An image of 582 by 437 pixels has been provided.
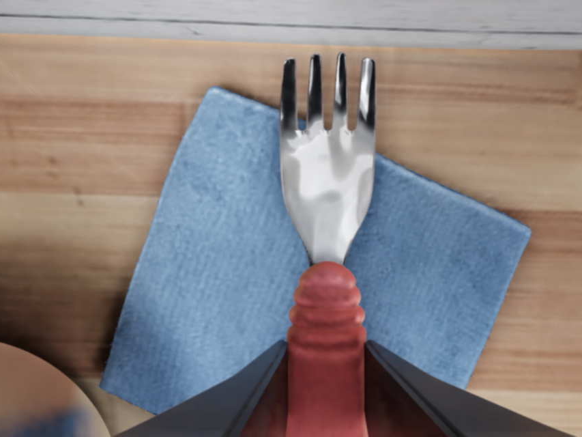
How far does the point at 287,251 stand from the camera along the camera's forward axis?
0.12 m

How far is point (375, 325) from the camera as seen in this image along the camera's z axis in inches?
4.92

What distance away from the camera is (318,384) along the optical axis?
9.6cm

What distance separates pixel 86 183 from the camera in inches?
5.23

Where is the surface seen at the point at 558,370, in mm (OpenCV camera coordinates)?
(89, 51, 131)

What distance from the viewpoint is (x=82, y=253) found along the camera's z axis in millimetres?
136

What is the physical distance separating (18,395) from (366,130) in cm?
11.3

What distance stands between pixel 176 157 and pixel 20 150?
52 mm

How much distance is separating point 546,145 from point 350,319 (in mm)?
85

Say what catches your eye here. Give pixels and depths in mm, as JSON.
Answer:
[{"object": "fork", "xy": [324, 385], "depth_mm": 96}]

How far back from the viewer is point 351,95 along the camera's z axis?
12.5 cm

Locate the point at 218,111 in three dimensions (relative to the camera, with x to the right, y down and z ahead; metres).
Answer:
(-0.021, -0.031, 0.121)

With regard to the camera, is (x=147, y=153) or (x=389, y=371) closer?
(x=389, y=371)

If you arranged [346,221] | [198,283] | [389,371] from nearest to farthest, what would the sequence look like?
[389,371] → [346,221] → [198,283]

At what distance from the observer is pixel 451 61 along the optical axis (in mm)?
122

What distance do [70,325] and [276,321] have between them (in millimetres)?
69

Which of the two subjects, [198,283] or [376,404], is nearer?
[376,404]

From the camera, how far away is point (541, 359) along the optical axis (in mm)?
131
